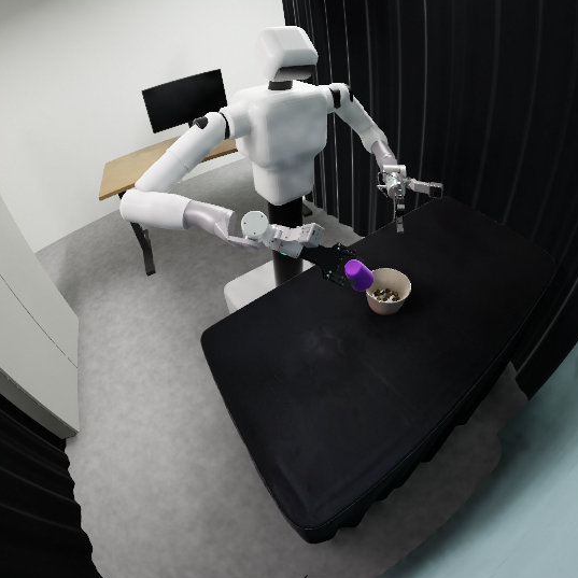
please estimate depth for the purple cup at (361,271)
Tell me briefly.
Estimated at 76 centimetres.
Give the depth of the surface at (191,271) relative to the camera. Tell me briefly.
225 centimetres from the camera.
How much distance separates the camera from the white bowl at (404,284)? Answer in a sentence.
It's about 88 centimetres away.
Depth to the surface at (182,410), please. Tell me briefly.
Depth: 149 centimetres.
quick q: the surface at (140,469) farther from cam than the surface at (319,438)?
Yes
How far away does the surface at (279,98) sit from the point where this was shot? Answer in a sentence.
It's about 79 centimetres away.
